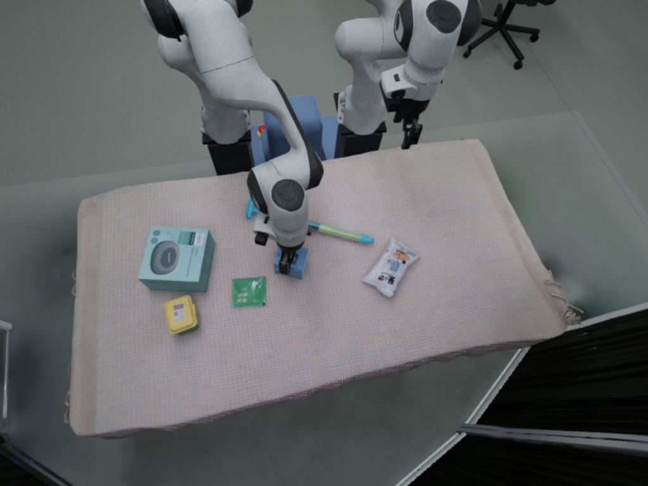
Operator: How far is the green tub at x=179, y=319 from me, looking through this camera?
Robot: 98.2 cm from the camera.
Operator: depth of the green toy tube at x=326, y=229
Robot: About 117.5 cm from the camera.
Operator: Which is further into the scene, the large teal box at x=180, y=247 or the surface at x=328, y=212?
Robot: That's the surface at x=328, y=212.
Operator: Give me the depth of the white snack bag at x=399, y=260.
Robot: I'd say 113.6 cm.
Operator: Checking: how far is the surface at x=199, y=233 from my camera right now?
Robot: Looks like 106.7 cm.
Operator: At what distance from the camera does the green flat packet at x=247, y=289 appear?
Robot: It's roughly 109.6 cm from the lens.
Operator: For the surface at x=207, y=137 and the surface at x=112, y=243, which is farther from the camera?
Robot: The surface at x=207, y=137 is the farther one.
